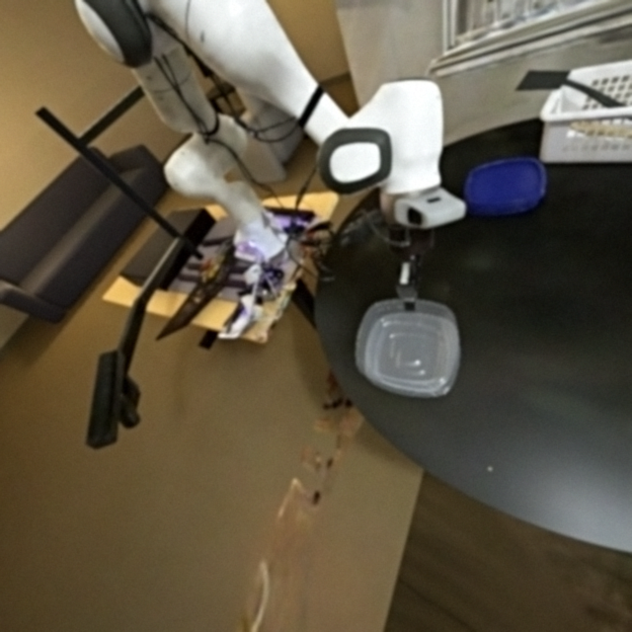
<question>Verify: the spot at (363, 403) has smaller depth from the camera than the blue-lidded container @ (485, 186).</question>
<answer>Yes.</answer>
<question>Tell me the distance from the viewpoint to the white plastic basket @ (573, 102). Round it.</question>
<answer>The depth is 27 inches.</answer>
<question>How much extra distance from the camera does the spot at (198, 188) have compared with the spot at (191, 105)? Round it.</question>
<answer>5 inches more distance.</answer>
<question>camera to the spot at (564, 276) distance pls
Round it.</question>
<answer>That's 21 inches.</answer>
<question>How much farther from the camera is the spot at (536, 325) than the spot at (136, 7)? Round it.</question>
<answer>The spot at (536, 325) is 6 inches farther back.</answer>
